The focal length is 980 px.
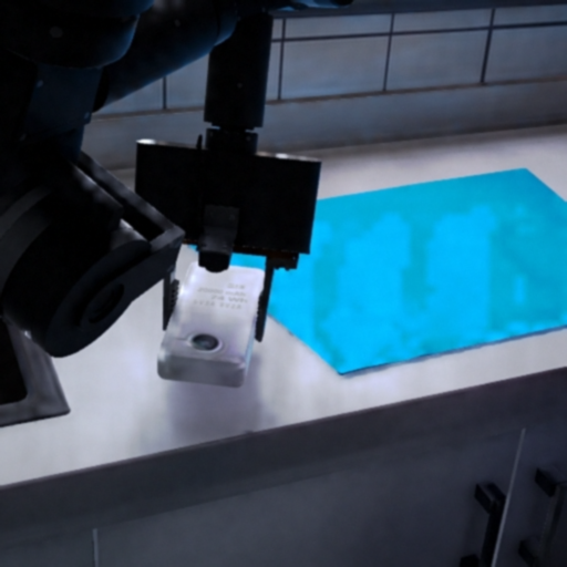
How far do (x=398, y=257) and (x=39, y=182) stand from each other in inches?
23.27

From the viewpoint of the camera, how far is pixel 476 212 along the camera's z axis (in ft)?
3.681

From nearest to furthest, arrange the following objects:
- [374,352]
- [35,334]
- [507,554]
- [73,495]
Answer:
[35,334], [73,495], [374,352], [507,554]

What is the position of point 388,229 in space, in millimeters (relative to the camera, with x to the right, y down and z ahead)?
(114, -58, 1071)

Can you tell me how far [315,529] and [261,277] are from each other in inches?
9.00

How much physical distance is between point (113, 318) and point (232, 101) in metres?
0.297

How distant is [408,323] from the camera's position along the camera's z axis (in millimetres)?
902

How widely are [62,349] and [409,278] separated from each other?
0.547m

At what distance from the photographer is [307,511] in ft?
2.809

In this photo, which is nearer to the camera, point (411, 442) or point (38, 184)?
point (38, 184)

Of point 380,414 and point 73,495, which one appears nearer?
point 73,495

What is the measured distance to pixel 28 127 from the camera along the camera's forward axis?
44.0cm

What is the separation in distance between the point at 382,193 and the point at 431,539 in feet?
1.346

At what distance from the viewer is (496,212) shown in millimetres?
1124

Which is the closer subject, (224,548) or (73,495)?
(73,495)

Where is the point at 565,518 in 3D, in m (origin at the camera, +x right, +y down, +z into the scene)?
(0.290, 0.242, 1.012)

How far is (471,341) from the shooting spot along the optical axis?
885 millimetres

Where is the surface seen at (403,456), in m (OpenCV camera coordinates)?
(0.106, 0.153, 0.870)

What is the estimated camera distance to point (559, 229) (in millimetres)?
1094

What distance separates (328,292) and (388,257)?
0.103 metres

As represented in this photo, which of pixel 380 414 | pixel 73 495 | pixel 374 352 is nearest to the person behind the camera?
pixel 73 495

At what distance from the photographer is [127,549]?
796mm

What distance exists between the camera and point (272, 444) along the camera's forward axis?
0.770 m
